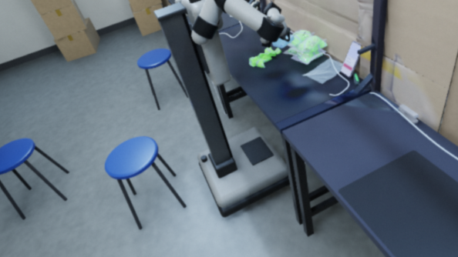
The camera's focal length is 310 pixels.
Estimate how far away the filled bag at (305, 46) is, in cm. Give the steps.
Physical span ≈ 15.6 cm
Endpoints: (296, 51), (322, 39)
Span in pixels = sqrt((322 - 296)^2 + (51 - 39)^2) = 29 px
Distance = focal length * physical span / span in pixels = 310 * 15.6 / 29 = 166.8 cm
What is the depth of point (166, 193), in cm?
213.2
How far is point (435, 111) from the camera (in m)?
1.137
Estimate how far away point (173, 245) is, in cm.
181.4
